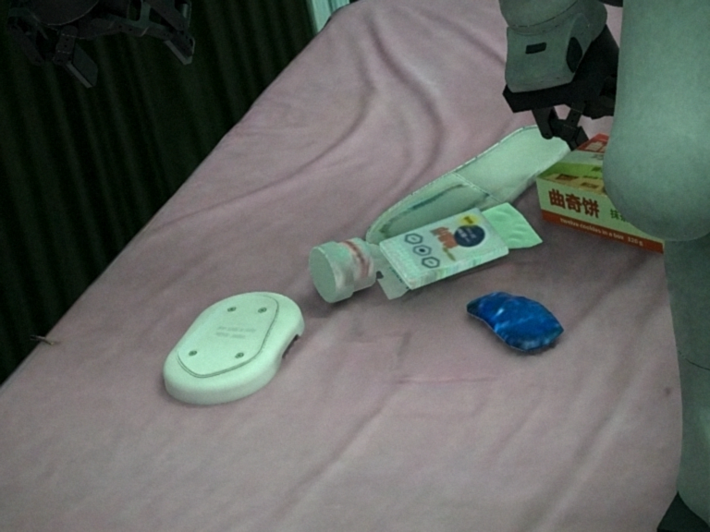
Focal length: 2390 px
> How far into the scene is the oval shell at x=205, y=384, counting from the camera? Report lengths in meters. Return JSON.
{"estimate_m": 2.14}
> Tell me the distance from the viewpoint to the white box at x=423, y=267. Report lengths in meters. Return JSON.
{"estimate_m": 2.26}
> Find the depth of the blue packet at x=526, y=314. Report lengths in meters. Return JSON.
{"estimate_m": 2.14}
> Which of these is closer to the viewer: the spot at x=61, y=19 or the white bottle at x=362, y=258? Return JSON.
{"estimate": "spot at x=61, y=19"}
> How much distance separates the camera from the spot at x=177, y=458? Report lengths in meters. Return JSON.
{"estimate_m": 2.08}
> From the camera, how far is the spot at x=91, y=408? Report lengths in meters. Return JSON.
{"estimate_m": 2.18}
